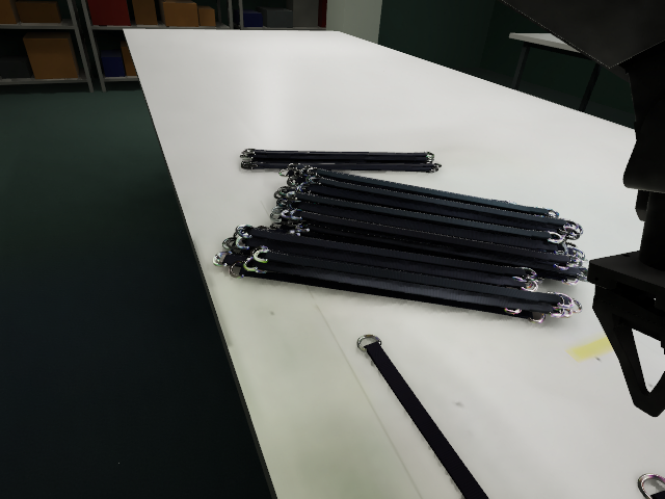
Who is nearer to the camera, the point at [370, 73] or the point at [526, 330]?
The point at [526, 330].
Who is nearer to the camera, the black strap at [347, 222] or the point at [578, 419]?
The point at [578, 419].
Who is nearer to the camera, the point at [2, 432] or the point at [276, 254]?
The point at [276, 254].
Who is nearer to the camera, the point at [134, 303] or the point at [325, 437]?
The point at [325, 437].
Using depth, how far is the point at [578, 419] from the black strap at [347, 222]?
32.7 cm.
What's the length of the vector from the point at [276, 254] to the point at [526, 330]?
29.7 cm.
